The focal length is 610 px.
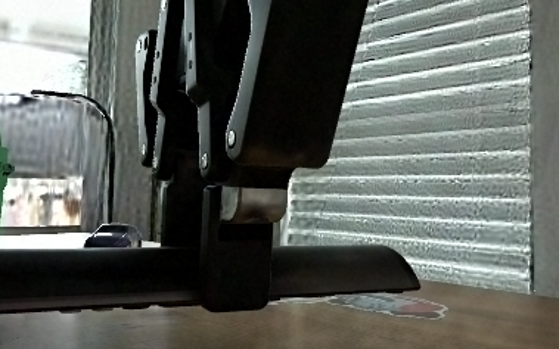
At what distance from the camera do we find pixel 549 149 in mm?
1321

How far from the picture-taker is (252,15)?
15.5 centimetres

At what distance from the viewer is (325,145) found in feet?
0.545

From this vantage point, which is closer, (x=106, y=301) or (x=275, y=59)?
(x=275, y=59)

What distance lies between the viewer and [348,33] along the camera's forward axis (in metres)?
0.156

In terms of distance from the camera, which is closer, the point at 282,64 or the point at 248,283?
the point at 282,64

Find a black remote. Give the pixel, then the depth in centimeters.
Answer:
(11,280), 16.3 centimeters

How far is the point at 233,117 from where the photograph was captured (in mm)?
162

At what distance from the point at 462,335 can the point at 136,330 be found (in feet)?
0.399

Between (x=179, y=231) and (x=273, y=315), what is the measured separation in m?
0.063

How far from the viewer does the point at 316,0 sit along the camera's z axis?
148 mm

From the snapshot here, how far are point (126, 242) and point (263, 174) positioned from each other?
0.286 metres

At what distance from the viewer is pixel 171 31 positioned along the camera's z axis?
207 millimetres

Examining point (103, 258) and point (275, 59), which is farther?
point (103, 258)

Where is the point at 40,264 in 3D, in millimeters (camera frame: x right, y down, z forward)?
(-67, 25, 170)

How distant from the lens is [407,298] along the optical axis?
30.9cm

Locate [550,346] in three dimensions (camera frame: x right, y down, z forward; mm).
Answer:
(96, 61, 218)
